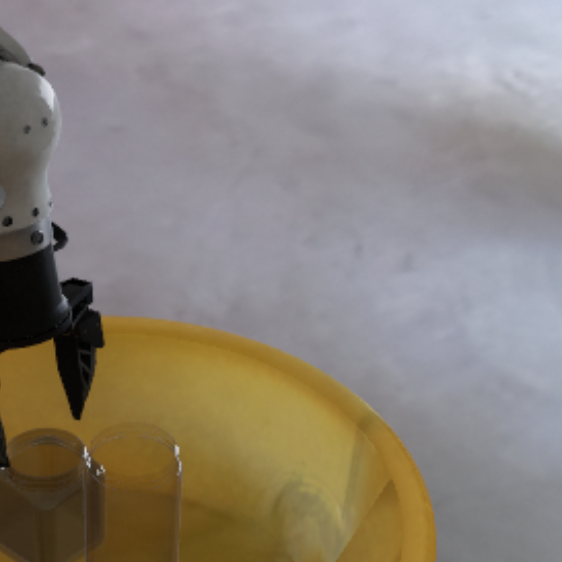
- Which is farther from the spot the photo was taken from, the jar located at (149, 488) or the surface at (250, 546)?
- The surface at (250, 546)
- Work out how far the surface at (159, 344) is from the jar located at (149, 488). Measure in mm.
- 205 millimeters
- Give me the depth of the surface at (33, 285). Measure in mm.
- 797 millimeters
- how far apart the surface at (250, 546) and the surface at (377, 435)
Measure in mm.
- 167 millimeters
